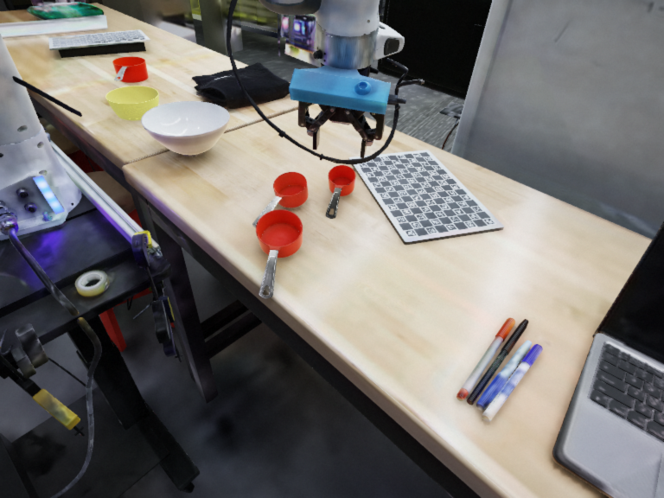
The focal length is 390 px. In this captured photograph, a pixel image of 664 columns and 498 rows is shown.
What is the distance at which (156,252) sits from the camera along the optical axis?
0.657 m

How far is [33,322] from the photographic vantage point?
1.874 ft

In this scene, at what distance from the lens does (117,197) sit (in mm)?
1250

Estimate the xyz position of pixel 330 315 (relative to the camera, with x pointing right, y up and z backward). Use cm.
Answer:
(-0.2, -9.2, -54.1)

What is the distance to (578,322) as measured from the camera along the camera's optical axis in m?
0.559

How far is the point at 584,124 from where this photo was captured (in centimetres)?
84.7

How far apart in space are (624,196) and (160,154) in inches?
40.14

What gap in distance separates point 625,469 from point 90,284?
749 millimetres

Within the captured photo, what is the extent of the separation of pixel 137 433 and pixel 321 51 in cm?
122.5

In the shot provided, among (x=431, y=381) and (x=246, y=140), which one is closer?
(x=431, y=381)

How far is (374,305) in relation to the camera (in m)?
0.559

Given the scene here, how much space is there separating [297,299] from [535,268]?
1.294ft

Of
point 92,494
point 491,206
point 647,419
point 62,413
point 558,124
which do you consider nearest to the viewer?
point 647,419

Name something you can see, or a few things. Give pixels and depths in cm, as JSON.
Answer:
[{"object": "tape roll", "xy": [99, 290], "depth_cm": 61.5}, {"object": "checkered board", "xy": [129, 43], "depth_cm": 133.5}, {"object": "red container", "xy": [277, 242], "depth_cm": 63.5}, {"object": "small red pot", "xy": [344, 178], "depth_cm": 78.5}, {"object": "white bowl", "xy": [172, 127], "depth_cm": 86.4}]

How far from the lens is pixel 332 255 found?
2.078 ft

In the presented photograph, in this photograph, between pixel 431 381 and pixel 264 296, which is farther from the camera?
pixel 264 296

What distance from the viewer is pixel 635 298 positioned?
0.515 meters

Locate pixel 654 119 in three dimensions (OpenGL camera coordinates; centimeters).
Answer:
(63.0, 25.3, -76.4)
